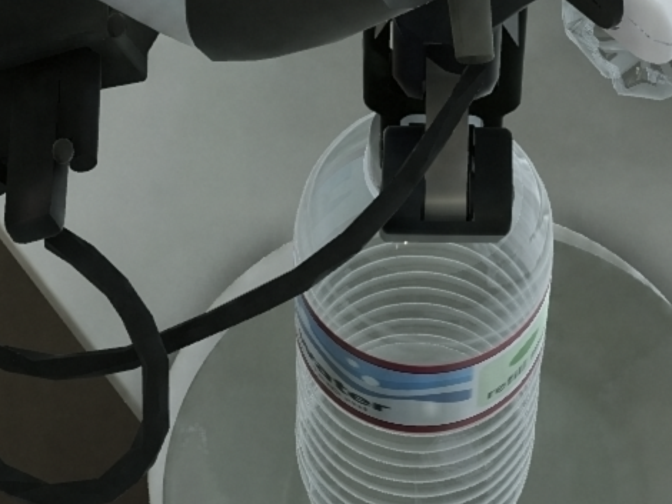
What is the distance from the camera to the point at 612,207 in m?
1.212

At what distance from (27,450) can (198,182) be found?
79.2 cm

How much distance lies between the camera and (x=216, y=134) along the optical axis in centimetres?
122.8

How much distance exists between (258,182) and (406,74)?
0.400m

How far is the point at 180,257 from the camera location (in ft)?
3.971

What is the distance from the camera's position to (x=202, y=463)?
3.820 ft

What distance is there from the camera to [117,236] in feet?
3.984

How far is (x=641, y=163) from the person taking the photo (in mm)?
1219

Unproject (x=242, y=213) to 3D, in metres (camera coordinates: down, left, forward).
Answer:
(-0.012, 0.029, 1.216)

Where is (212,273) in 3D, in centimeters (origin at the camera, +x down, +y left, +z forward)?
(0.6, 3.8, 120.8)

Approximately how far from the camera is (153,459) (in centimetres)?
74.8

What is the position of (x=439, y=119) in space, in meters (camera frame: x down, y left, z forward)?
(-0.025, -0.020, 0.757)

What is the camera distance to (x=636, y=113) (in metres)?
1.226

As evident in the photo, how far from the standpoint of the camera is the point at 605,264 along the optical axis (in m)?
1.184
